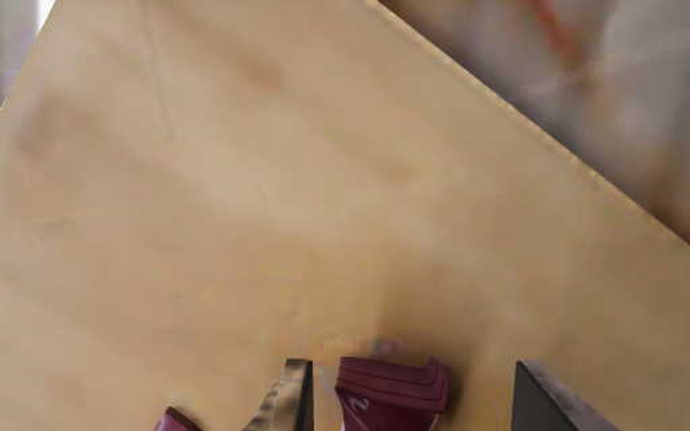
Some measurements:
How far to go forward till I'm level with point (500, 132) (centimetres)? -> about 2.6 cm
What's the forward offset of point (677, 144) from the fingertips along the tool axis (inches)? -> about 1.6 in
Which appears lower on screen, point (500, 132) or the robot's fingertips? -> the robot's fingertips
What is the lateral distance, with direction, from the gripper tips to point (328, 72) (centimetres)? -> 2.2 cm to the left
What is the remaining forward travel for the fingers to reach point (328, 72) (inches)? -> about 1.0 in
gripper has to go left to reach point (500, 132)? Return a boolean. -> false
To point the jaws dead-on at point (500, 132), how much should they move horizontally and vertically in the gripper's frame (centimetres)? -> 2.9 cm to the right, then 6.6 cm up
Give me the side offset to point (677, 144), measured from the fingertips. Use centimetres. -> 9.5 cm to the right
